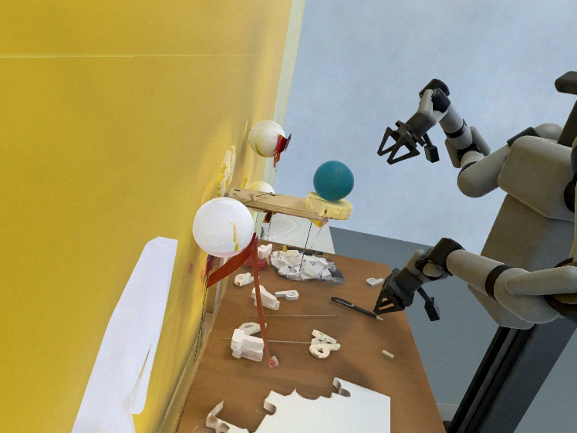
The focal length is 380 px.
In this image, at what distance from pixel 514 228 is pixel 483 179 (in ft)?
0.496

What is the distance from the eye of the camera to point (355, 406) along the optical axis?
0.694 meters

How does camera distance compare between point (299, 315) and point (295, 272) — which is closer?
point (299, 315)

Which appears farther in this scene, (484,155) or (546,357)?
(484,155)

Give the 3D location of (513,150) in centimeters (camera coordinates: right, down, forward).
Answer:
(50.4, -14.7, 85.1)

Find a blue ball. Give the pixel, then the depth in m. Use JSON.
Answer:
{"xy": [336, 184], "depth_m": 0.741}

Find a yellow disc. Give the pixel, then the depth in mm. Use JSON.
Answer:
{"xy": [322, 205], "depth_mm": 751}

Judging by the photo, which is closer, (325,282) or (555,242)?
(555,242)

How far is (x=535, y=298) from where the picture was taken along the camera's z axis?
1.794 ft

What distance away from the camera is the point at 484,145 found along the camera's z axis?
1.172 meters

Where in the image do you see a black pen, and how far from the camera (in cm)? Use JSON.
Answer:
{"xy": [359, 309], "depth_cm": 97.7}

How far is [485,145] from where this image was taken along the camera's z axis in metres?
1.173

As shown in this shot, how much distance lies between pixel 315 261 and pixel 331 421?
0.521 m

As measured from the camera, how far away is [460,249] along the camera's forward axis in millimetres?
743

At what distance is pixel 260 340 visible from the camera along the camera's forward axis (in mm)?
765

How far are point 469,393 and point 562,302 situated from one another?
0.740 meters

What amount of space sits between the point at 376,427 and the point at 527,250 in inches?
19.08

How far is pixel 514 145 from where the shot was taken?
84.9 cm

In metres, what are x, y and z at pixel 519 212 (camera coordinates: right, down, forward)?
(0.515, -0.009, 0.846)

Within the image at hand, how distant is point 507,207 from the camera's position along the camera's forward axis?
886 millimetres
